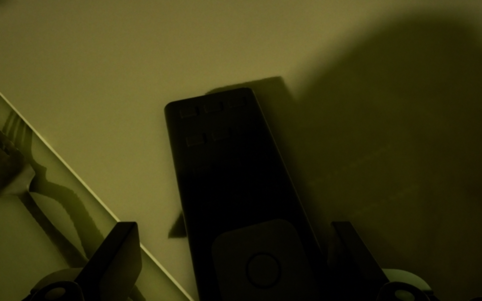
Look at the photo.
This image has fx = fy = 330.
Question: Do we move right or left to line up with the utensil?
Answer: To grasp the utensil, the jaws have to slide left.

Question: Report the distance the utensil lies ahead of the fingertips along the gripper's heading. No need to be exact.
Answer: The utensil lies ahead of the gripper tips, along the gripper axis, by 5 cm.

